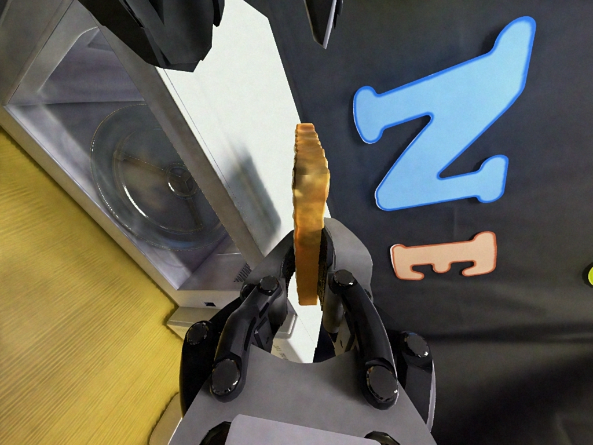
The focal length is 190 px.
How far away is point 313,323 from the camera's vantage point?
0.28 m

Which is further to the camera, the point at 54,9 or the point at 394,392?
the point at 54,9

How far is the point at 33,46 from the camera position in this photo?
0.14 metres

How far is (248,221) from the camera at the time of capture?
18.0cm

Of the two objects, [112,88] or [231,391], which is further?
[112,88]

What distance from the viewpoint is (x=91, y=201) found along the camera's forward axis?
9.32 inches

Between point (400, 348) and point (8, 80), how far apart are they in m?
0.35

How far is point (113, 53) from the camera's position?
8.87 inches

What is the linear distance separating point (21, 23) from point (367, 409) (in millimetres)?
297

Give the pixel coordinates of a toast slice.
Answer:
[307, 157]

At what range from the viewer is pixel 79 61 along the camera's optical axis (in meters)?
0.21

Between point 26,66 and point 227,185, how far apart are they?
184mm

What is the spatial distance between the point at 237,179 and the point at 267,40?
245 mm

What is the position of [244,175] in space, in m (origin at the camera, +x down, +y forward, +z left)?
(-0.044, 0.183, 0.050)

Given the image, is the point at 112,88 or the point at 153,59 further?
the point at 112,88

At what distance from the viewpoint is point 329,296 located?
83mm

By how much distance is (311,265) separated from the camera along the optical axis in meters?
0.11

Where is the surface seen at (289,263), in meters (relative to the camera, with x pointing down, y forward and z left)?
(0.022, 0.104, 0.004)
